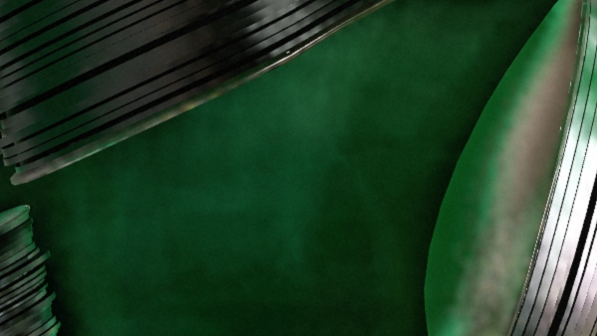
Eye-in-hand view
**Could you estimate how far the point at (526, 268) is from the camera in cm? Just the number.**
11.6

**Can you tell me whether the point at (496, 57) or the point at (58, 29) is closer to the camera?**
point at (58, 29)

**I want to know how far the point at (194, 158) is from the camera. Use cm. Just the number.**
15.9

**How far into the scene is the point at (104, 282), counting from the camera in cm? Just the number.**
16.5

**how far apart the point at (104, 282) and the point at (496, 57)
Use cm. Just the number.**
7.4

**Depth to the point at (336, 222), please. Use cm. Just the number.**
16.0

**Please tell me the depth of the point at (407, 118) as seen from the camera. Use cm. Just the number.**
15.5

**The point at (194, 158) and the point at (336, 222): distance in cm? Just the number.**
2.5

